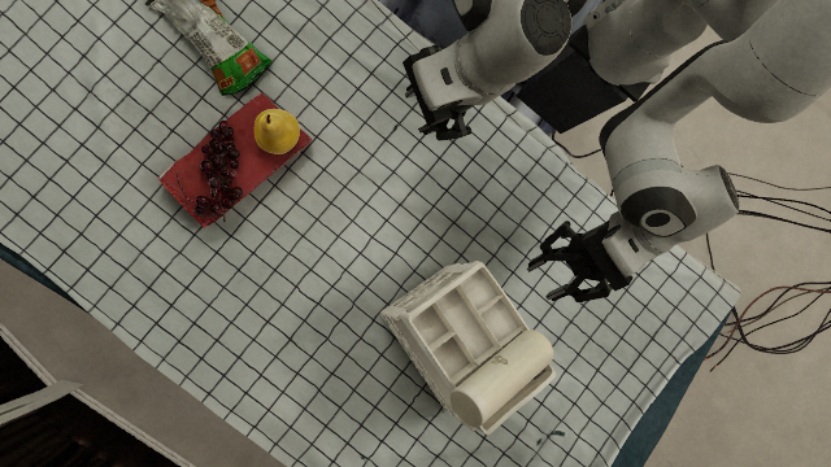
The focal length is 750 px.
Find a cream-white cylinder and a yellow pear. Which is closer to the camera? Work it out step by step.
Cream-white cylinder: at (501, 388), depth ≈ 106.3 cm
Yellow pear: at (269, 125), depth ≈ 117.8 cm
Comparison: 106.3 < 117.8
Answer: cream-white cylinder
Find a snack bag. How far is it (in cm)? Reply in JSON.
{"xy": [230, 52], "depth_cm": 126.8}
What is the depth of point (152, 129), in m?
1.280
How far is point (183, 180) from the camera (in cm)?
123.6
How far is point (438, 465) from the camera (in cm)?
133.5
